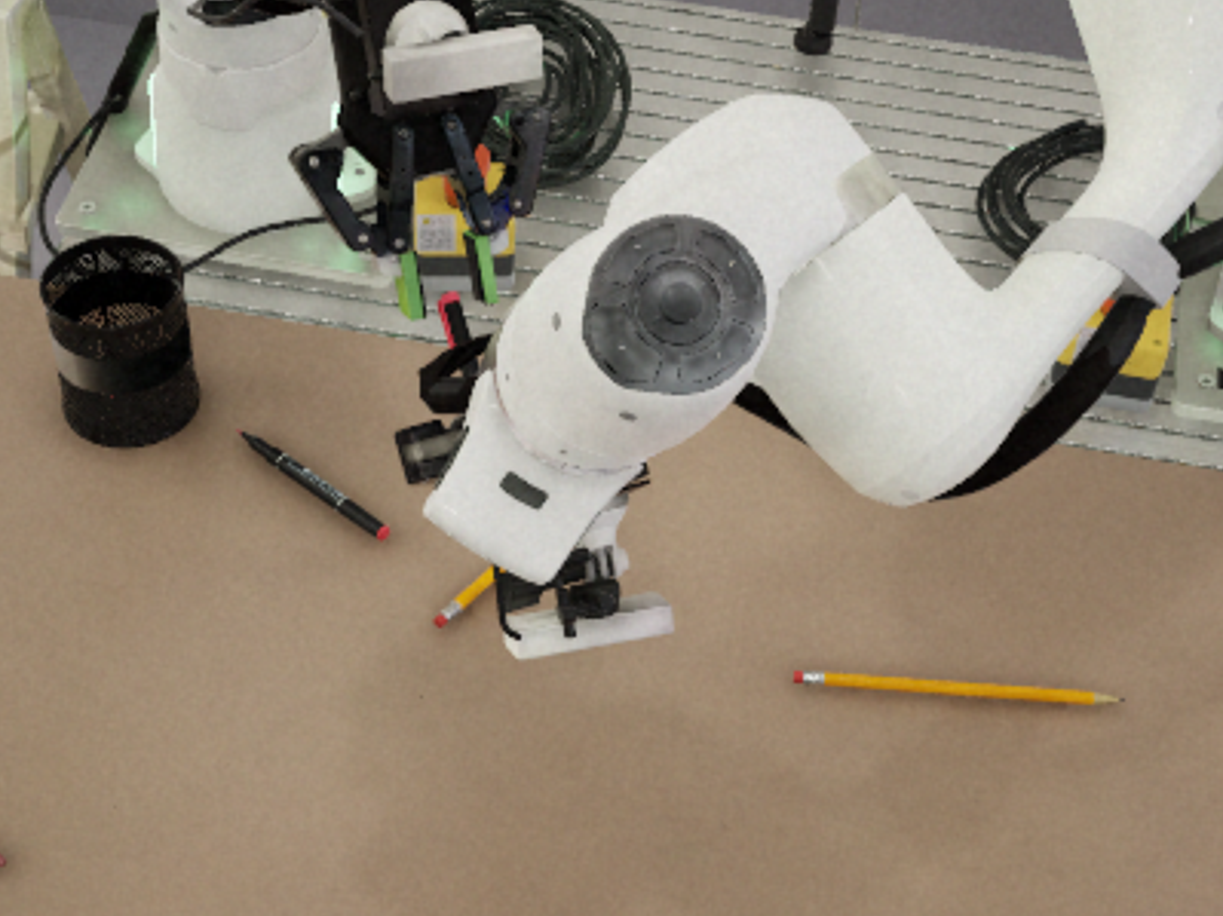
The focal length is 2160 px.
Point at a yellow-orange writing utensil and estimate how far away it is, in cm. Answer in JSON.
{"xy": [893, 684], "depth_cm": 119.2}
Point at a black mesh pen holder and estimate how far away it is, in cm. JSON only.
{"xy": [157, 393], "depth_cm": 127.6}
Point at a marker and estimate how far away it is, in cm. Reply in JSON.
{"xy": [304, 476], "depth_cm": 127.3}
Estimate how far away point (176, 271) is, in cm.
127.9
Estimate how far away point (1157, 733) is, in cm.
118.6
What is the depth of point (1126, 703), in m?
1.20
